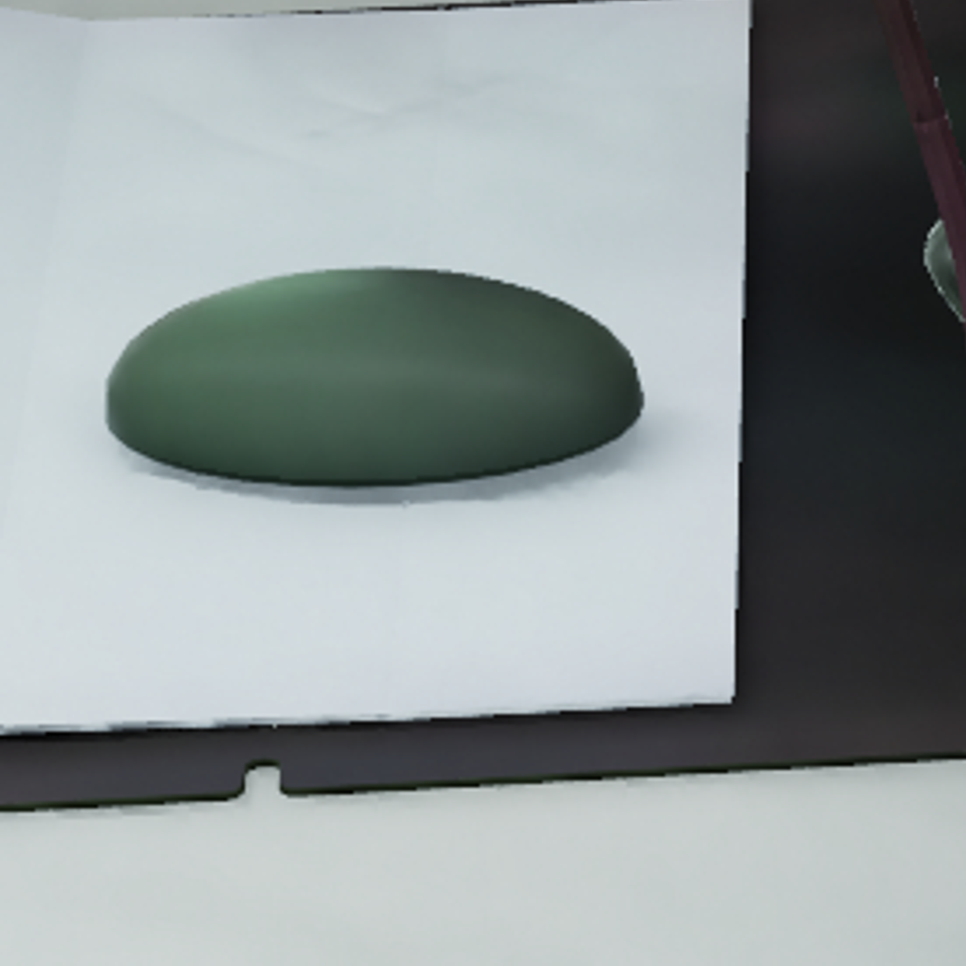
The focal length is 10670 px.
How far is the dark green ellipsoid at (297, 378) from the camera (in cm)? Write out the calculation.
Real size ≈ 9.4 cm
Edges: (105, 378), (640, 378)
Size in pixels = 640 - 105 = 535 px
Depth = focal length * real size / size in pixels = 10670 * 9.4 / 535 = 187.5 cm
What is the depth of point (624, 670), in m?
1.793
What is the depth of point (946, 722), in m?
1.775
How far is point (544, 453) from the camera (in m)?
1.854
